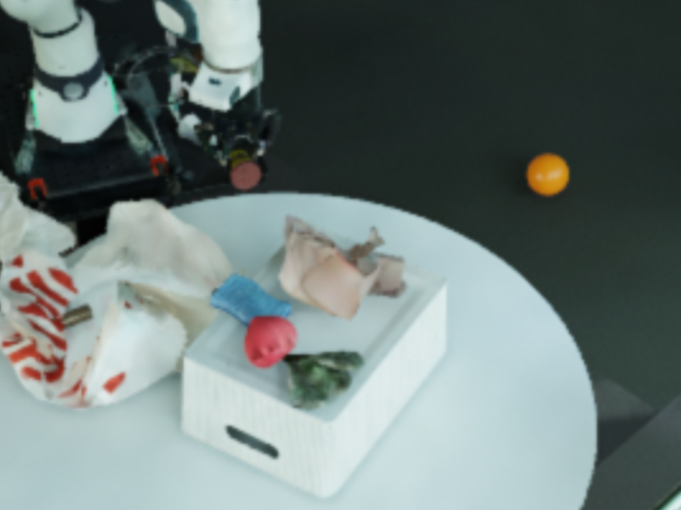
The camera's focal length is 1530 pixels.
Q1. How far back from the lens is the white plastic bag @ <164, 258>?
A1. 262cm.

Q2. Depth reading at the spot at pixel <200, 225>?
A2. 272cm.

Q3. How much distance lies between the spot at pixel <309, 205> and the white plastic bag @ <164, 258>, point to point?
A3. 30cm.

Q4. Next: the spot at pixel <373, 207> or the spot at pixel <11, 506>, which is closer to the camera?
A4. The spot at pixel <11, 506>.

Q5. Does the spot at pixel <309, 205> fall at a range of less than 400cm from the camera?
A5. Yes.

Q6. What distance is the spot at pixel <238, 368> from the camera at?
A6. 225cm.

Q7. Guess how far the spot at pixel <212, 248> is from the lens.
A7. 258cm.

